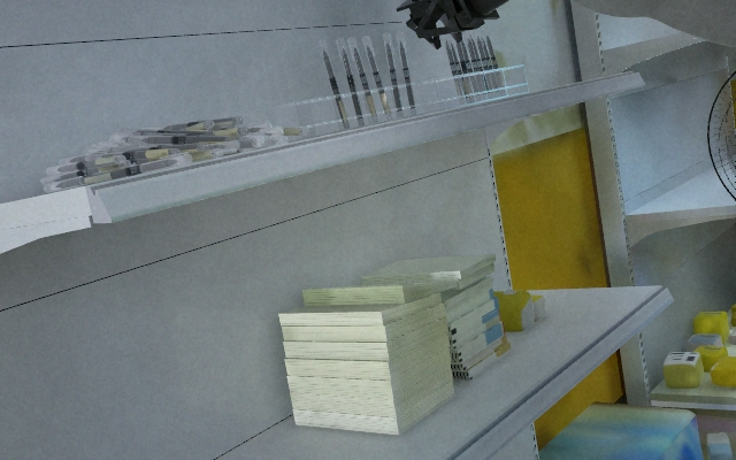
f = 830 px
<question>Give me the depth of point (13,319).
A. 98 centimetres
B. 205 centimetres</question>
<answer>A</answer>
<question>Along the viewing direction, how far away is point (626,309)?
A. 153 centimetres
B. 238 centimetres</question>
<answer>A</answer>
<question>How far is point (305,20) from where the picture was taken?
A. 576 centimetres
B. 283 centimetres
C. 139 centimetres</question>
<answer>C</answer>
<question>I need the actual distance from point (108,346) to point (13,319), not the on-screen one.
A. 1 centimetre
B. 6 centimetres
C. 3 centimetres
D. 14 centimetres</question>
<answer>D</answer>
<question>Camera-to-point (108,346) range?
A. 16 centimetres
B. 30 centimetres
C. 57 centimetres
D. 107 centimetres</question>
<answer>D</answer>
